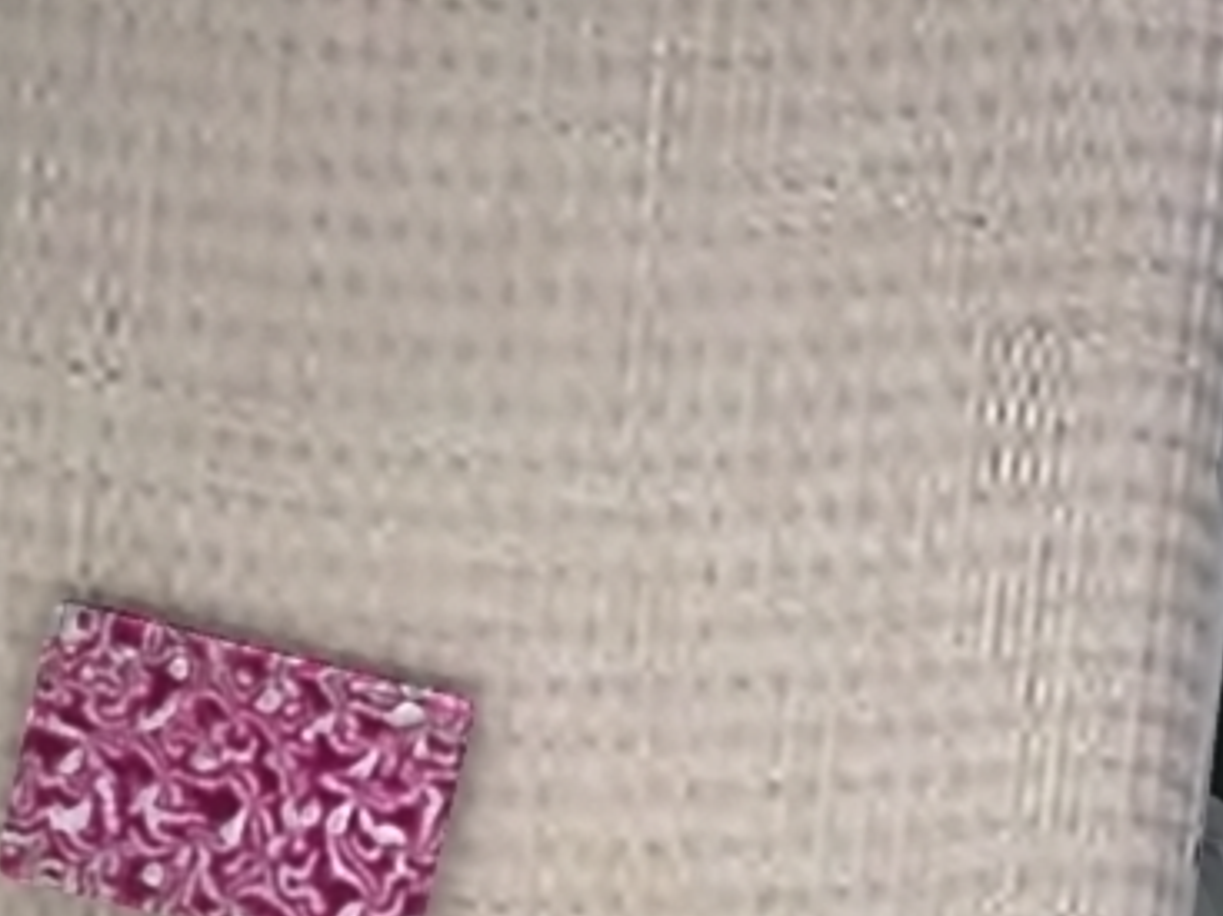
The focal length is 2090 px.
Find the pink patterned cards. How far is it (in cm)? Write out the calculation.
Location: (328, 844)
Edges: (23, 737), (442, 837)
Apparent size = sqrt((442 - 23)^2 + (837 - 737)^2) = 431 px
True size ≈ 8.7 cm
Depth = focal length * true size / apparent size = 2090 * 8.7 / 431 = 42.2 cm
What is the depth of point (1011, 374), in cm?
43.2
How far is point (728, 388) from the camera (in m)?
0.430
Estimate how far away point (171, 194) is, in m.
0.421
